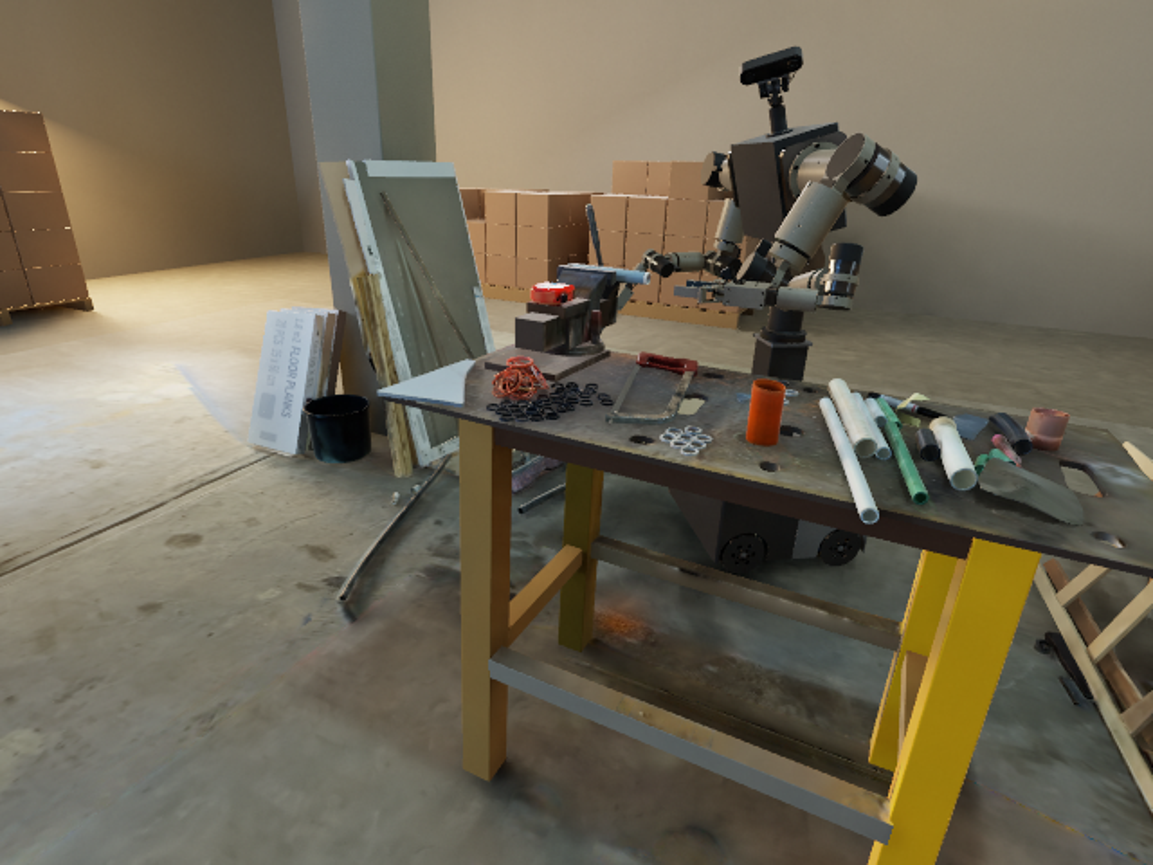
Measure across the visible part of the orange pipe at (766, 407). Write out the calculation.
True size: about 10.1 cm
Edges: (761, 444), (770, 380)
Size in the image = sqrt((770 - 761)^2 + (444 - 380)^2) = 65 px
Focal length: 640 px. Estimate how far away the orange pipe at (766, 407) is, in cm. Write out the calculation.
Depth = focal length * true size / size in the image = 640 * 10.1 / 65 = 99.4 cm
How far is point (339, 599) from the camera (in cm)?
186.3
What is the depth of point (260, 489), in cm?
247.1
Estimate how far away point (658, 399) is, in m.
1.165
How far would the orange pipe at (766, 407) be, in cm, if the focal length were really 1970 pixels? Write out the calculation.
Depth = focal length * true size / size in the image = 1970 * 10.1 / 65 = 306.1 cm
